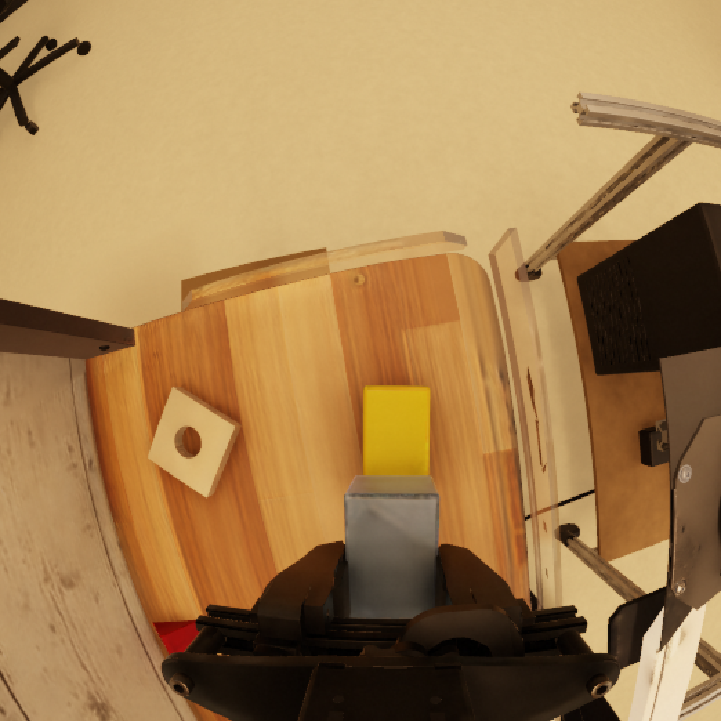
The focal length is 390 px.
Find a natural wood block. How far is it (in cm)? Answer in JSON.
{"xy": [170, 445], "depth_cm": 18.6}
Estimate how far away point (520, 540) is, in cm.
20.0
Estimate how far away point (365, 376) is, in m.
0.196
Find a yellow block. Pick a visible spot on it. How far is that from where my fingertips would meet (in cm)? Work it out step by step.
Where the fingertips would meet: at (392, 570), depth: about 12.9 cm
Yellow block: at (386, 450), depth: about 16.8 cm
Forward = object depth - fingertip depth = 16.8 - 12.9 = 3.9 cm
Right of the fingertips: about -0.3 cm
Down from the fingertips: about -3.8 cm
Total distance = sqrt(forward^2 + right^2 + down^2) = sqrt(3.9^2 + (-0.3)^2 + (-3.8)^2) = 5.5 cm
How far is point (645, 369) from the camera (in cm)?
42.2
